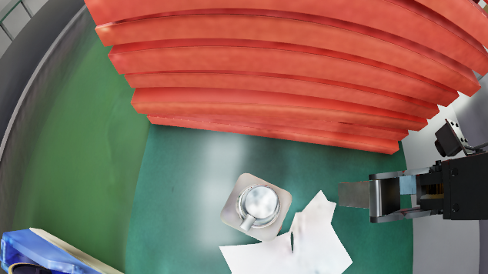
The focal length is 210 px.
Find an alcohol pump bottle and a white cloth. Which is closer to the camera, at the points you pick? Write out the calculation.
Alcohol pump bottle: at (262, 233), depth ≈ 17.4 cm
White cloth: at (267, 266), depth ≈ 22.7 cm
Depths: 17.4 < 22.7
Closer to the camera: alcohol pump bottle
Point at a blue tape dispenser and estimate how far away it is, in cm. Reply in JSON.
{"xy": [41, 248], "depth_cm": 16.3}
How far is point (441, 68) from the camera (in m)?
0.122
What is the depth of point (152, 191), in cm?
26.4
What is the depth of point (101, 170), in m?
0.273
